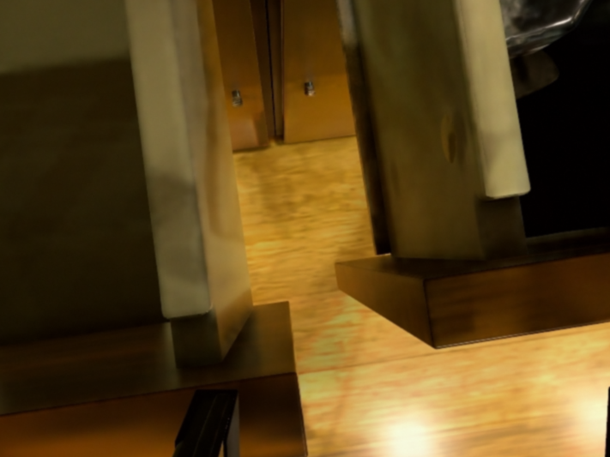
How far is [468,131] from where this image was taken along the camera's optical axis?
166 mm

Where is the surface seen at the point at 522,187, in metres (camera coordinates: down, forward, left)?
(-0.011, 0.160, -0.056)

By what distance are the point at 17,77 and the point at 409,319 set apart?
270 mm

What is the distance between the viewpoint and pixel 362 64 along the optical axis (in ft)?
1.017

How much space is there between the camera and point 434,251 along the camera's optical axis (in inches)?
8.70

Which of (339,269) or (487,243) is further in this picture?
(339,269)

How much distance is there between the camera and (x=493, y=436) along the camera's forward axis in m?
1.085

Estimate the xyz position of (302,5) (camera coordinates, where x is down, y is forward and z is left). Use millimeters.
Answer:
(-181, 497, 2)

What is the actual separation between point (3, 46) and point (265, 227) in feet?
2.536

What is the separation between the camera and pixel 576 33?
0.239 meters

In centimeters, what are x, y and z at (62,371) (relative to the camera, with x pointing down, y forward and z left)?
(4.4, 18.9, 7.5)

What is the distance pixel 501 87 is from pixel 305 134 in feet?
2.891

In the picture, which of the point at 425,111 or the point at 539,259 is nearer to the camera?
the point at 539,259

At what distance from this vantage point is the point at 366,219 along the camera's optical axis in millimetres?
1096

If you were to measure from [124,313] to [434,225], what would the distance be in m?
0.183

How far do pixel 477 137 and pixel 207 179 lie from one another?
0.081m

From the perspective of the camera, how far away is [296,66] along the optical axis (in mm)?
655

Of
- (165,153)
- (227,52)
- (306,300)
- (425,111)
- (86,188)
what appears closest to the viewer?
(165,153)

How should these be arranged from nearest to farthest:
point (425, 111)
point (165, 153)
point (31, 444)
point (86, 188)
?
point (31, 444)
point (165, 153)
point (425, 111)
point (86, 188)

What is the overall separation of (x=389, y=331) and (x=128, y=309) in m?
0.814

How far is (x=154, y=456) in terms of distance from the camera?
134mm

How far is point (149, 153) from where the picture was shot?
15.7 centimetres

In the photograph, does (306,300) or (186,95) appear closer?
(186,95)
